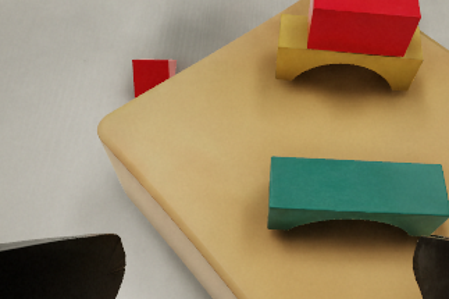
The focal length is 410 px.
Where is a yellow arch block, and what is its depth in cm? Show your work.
Location: (289, 41)
Opposite edges: (278, 46), (423, 59)
Size in pixels = √((423 - 278)² + (59 - 46)²) = 146 px
Actual size ≈ 7.5 cm
Distance = focal length × actual size / size in pixels = 410 × 7.5 / 146 = 21.1 cm
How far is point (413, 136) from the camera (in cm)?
21.7
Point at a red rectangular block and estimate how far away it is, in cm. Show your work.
Location: (344, 2)
Opposite edges: (308, 11), (419, 20)
Size in pixels = √((419 - 308)² + (20 - 11)²) = 111 px
Actual size ≈ 5.1 cm
Distance = focal length × actual size / size in pixels = 410 × 5.1 / 111 = 18.8 cm
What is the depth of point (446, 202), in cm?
17.1
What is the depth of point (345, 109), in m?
0.22
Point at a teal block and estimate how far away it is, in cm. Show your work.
Location: (378, 198)
Opposite edges: (268, 192), (448, 201)
Size in pixels = √((448 - 268)² + (201 - 192)²) = 180 px
Actual size ≈ 7.5 cm
Distance = focal length × actual size / size in pixels = 410 × 7.5 / 180 = 17.1 cm
